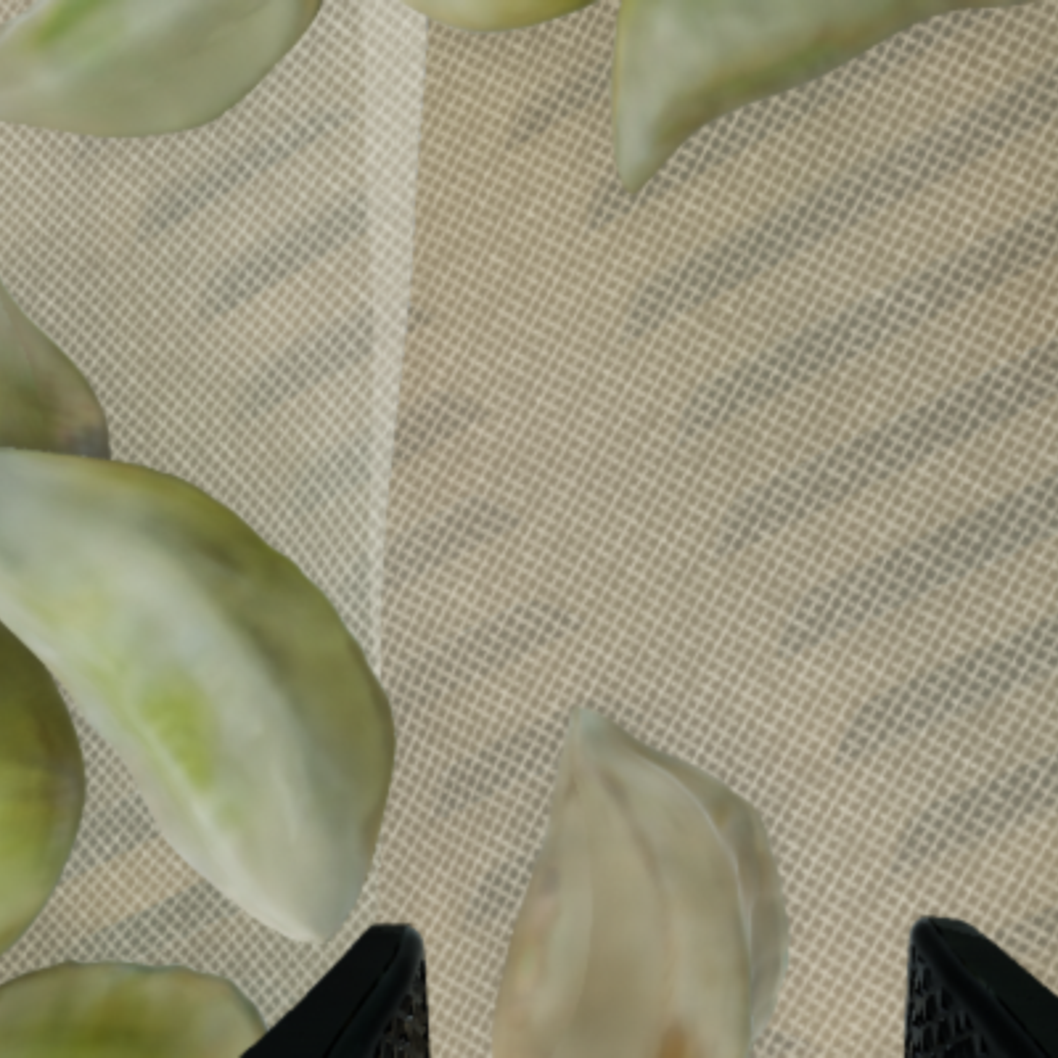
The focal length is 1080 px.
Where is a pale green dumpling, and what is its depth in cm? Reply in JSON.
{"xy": [99, 559], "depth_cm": 11.2}
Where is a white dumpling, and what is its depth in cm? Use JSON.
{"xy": [609, 948], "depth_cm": 11.1}
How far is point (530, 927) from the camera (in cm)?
11.8
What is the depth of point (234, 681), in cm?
11.4
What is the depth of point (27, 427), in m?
0.13
